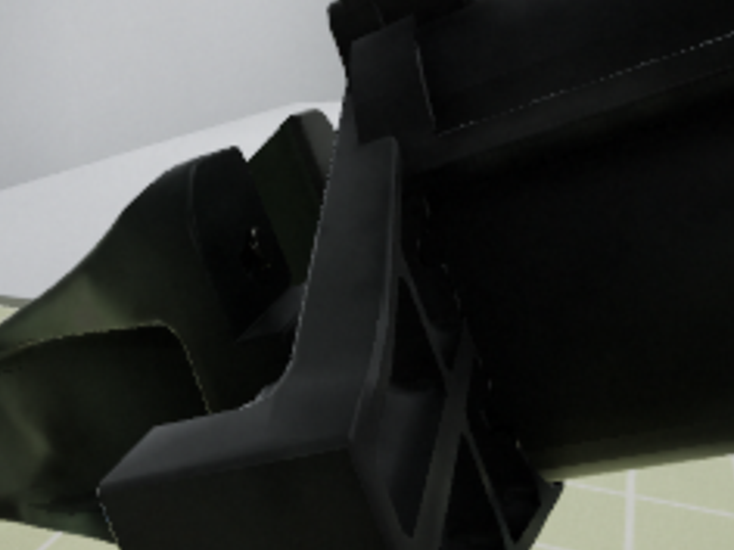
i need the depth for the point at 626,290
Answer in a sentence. Measured from the camera, the point at 626,290 is 8.9 cm away.
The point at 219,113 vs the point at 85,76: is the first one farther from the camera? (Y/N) Y
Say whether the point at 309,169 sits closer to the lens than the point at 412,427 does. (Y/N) N
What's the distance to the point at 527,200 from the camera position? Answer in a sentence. In camera coordinates, the point at 527,200 has a depth of 9.0 cm.
